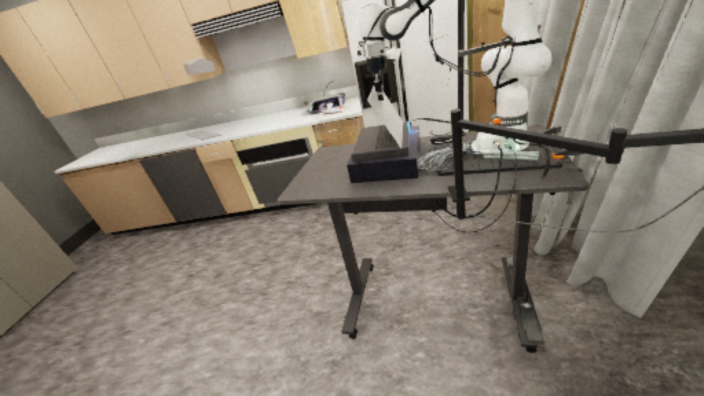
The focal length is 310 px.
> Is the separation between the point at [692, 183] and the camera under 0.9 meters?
no
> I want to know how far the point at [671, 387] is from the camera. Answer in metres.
1.33 meters
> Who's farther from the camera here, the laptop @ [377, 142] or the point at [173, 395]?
the point at [173, 395]
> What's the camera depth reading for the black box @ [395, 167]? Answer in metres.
1.32 meters
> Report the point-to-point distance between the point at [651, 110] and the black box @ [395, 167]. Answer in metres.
0.94 meters
